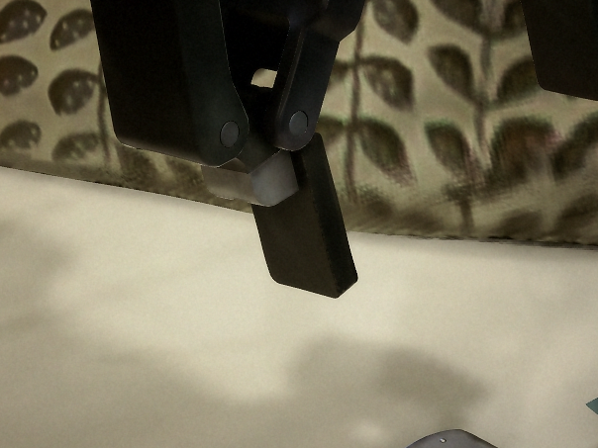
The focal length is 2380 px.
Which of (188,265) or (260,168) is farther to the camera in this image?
(188,265)

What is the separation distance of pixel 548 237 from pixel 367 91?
0.072 metres

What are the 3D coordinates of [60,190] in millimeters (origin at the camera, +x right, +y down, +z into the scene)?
(-78, -11, 780)

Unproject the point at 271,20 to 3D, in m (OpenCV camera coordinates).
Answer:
(-0.006, -0.042, 0.486)

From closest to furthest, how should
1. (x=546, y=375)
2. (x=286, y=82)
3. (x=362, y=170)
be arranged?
(x=286, y=82)
(x=546, y=375)
(x=362, y=170)

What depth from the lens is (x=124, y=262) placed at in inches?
29.23

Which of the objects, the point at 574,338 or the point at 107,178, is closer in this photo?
the point at 574,338

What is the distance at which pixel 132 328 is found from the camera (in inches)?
28.13

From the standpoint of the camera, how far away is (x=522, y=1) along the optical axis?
559mm

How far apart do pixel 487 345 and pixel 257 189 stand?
0.224 metres

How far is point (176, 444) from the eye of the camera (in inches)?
26.28

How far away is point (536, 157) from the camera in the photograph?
2.358 feet

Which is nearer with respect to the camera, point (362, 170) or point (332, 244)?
point (332, 244)

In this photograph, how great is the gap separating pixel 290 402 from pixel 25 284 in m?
0.107

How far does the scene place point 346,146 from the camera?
2.394 feet

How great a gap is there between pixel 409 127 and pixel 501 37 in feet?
0.129

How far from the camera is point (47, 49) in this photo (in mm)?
767

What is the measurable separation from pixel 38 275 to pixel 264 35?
0.267m

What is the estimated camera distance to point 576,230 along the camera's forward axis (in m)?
0.728

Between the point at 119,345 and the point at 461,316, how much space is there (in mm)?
102

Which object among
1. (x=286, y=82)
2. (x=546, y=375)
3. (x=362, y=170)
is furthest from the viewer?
(x=362, y=170)

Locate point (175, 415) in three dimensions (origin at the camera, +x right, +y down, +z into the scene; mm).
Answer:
(-35, 55, 678)

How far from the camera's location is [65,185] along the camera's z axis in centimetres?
78.2
